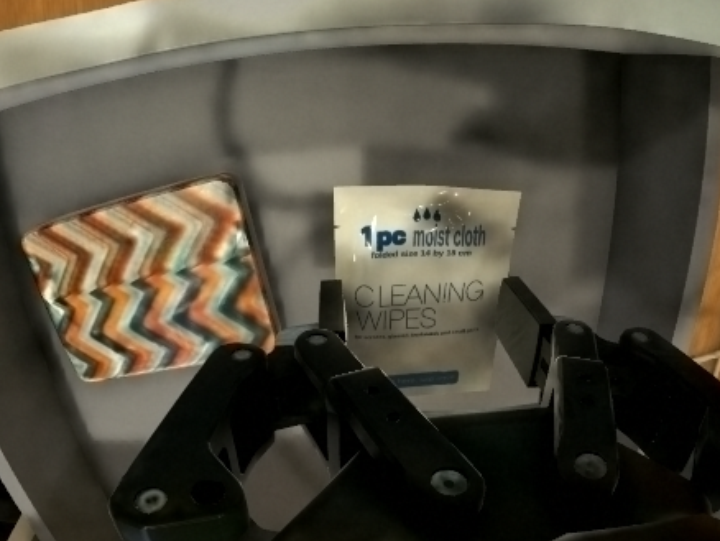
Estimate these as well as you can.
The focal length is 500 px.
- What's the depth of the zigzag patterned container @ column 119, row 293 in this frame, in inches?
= 7.8
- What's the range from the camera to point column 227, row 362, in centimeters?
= 11.2
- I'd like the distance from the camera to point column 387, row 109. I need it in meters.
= 0.194
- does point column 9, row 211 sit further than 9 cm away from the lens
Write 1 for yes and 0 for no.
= 1
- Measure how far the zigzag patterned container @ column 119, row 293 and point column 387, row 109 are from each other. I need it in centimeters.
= 13.7
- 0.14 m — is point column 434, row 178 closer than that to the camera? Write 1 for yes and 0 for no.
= 0
